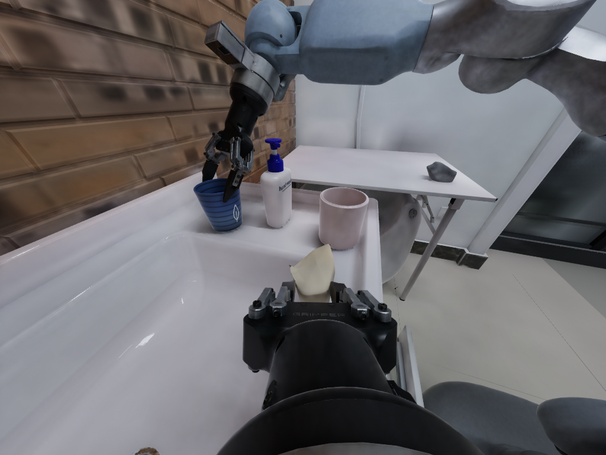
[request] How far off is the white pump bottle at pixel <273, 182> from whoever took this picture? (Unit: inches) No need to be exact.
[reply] 13
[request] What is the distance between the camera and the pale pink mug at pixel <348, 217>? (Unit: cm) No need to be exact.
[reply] 29
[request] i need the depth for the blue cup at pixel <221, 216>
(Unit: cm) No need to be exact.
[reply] 35
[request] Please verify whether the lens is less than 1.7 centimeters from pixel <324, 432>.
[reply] Nope
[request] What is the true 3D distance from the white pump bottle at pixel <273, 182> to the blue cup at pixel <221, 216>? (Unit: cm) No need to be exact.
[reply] 12
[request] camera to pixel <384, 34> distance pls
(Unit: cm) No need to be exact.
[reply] 25
